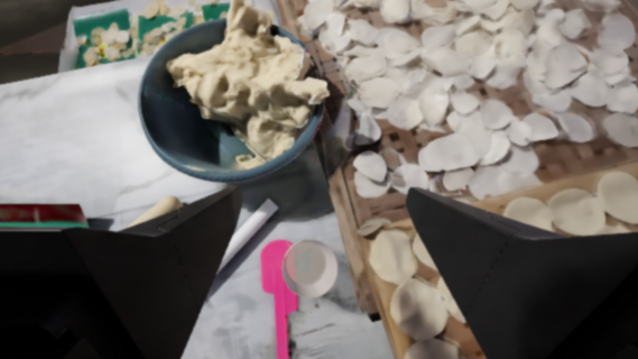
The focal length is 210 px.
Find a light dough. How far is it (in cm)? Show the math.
Location: (270, 73)
Endpoints: (214, 46), (302, 127)
Size in the image = √((302 − 214)² + (127 − 46)²) = 120 px
Actual size ≈ 15.3 cm
Distance = focal length × actual size ÷ size in the image = 210 × 15.3 ÷ 120 = 26.8 cm
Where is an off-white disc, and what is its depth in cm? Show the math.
Location: (446, 153)
Endpoints: (418, 158), (471, 147)
Size in the image = √((471 − 418)² + (158 − 147)²) = 54 px
Actual size ≈ 7.2 cm
Distance = focal length × actual size ÷ size in the image = 210 × 7.2 ÷ 54 = 28.0 cm
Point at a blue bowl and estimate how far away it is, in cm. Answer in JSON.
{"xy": [158, 99], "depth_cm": 27.6}
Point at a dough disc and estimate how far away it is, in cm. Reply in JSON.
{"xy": [617, 198], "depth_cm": 24.9}
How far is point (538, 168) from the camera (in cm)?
28.3
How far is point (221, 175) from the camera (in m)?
0.235
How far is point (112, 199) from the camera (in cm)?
31.5
